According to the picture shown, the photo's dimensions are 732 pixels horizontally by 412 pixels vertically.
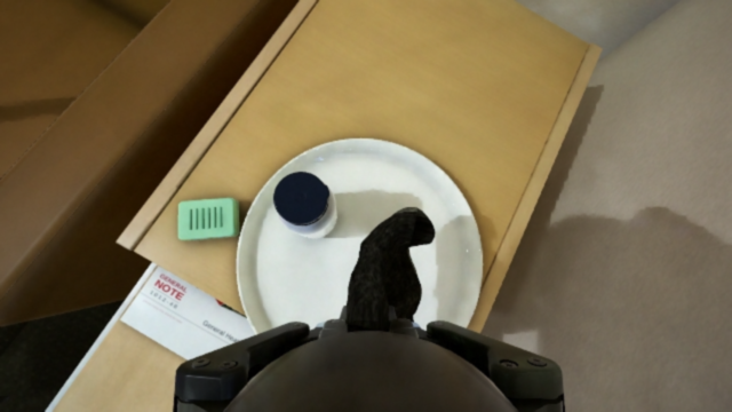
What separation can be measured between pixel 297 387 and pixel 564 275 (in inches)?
16.82

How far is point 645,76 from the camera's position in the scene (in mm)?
415

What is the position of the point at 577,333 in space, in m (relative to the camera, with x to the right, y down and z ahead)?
(0.239, 0.144, 0.300)

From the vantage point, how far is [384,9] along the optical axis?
36.2 cm

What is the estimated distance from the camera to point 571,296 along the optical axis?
0.330m

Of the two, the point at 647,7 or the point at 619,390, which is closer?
the point at 619,390

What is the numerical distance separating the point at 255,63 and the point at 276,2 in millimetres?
171

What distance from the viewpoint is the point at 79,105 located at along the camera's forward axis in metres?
0.337

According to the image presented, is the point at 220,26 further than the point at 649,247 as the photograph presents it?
Yes

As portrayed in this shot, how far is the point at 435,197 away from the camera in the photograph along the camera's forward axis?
31.6 cm

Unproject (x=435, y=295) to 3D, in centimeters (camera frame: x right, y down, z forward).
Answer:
(7.7, 10.0, 29.6)

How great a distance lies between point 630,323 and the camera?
25.7 centimetres

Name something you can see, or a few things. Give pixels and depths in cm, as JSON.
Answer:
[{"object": "black sock", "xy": [400, 231], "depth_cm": 17.4}, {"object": "mint-green rounded block", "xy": [192, 221], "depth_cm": 27.6}]

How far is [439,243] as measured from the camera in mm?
307

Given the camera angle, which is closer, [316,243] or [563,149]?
[316,243]

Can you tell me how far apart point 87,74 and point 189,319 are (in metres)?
0.634

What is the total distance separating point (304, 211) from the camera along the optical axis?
0.192 metres

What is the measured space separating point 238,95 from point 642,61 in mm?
634
